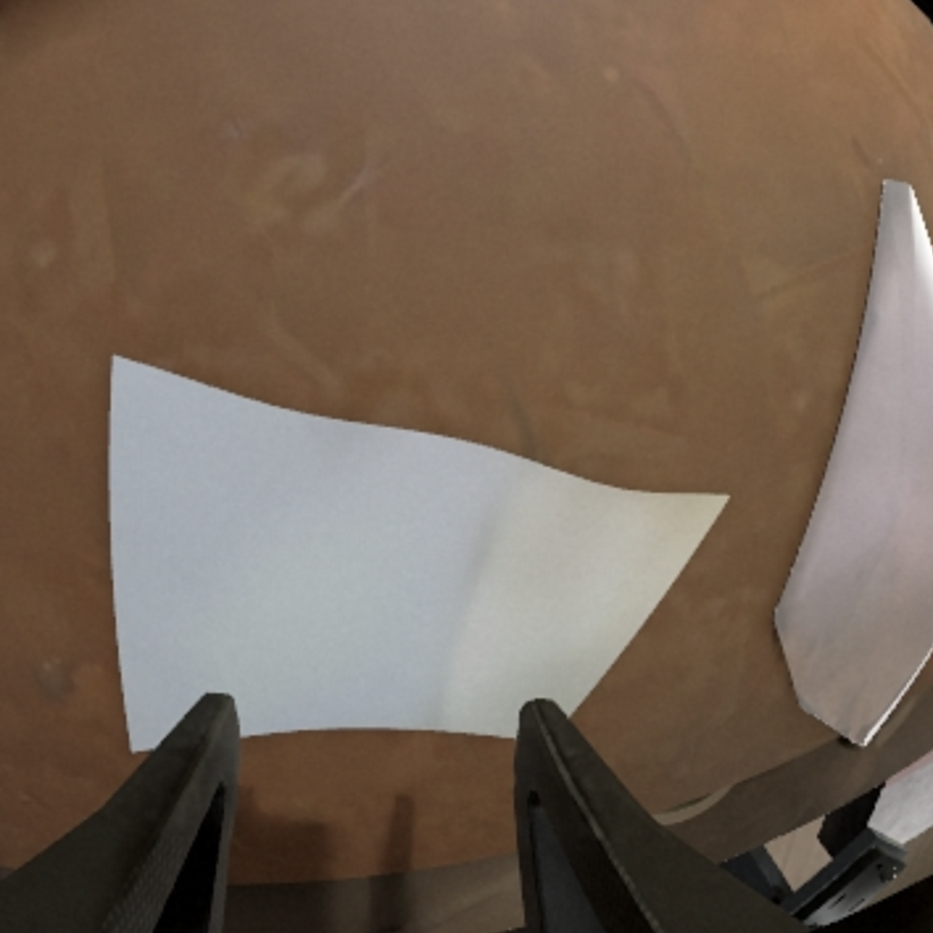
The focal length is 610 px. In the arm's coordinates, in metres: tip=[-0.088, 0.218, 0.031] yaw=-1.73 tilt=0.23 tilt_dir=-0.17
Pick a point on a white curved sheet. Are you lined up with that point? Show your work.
White curved sheet: pixel (288, 589)
Where the gripper would land: (378, 534)
Gap right in the image ≈ -0.027 m
Gap up in the image ≈ -0.020 m
Image right, in the arm's axes = (cos(yaw), sin(yaw)) = (cos(-1.73), sin(-1.73)) = (-0.159, -0.987)
Image up, in the arm's axes = (-sin(yaw), cos(yaw)) = (0.987, -0.159)
Move = gap right × image right + gap up × image up = -0.027 × (-0.159, -0.987) + (-0.020) × (0.987, -0.159) = (-0.015, 0.030) m
Goal = tip + move = (-0.088, 0.218) + (-0.015, 0.030) = (-0.103, 0.248) m
Length of the move = √((-0.015)² + 0.030²) = 0.034 m
Lined up (within 0.02 m)? 0.034 ≥ 0.02, so no
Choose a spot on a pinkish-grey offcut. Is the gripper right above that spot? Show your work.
Pinkish-grey offcut: pixel (918, 512)
Where the gripper would land: (378, 534)
Gap right in the image ≈ 0.218 m
Gap up in the image ≈ 0.006 m
Image right, in the arm's axes = (cos(yaw), sin(yaw)) = (cos(-1.73), sin(-1.73)) = (-0.159, -0.987)
Image up, in the arm's axes = (-sin(yaw), cos(yaw)) = (0.987, -0.159)
Move = gap right × image right + gap up × image up = 0.218 × (-0.159, -0.987) + 0.006 × (0.987, -0.159) = (-0.029, -0.216) m
Goal = tip + move = (-0.088, 0.218) + (-0.029, -0.216) = (-0.117, 0.002) m
Length of the move = √((-0.029)² + (-0.216)²) = 0.218 m
Lined up (within 0.02 m)? 0.218 ≥ 0.02, so no
